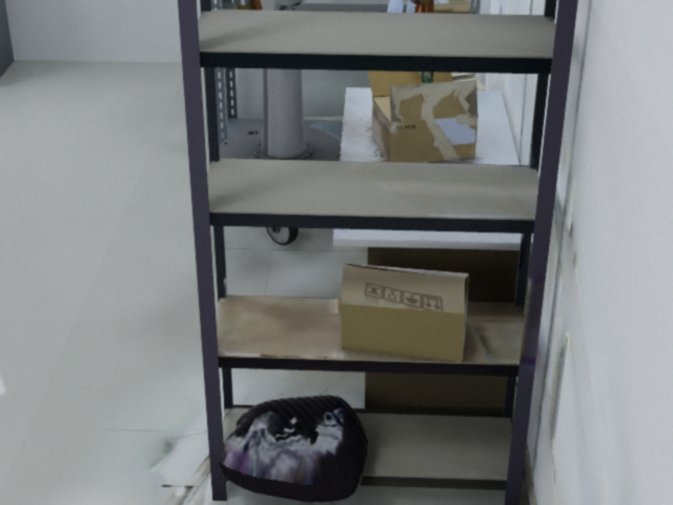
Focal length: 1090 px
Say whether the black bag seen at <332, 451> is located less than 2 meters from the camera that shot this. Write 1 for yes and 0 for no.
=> 0
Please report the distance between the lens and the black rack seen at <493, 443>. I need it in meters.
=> 3.33
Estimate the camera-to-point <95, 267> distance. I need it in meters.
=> 4.46
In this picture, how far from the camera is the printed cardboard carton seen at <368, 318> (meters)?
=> 2.97
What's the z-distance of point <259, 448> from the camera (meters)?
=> 3.18
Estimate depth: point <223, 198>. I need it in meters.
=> 2.85
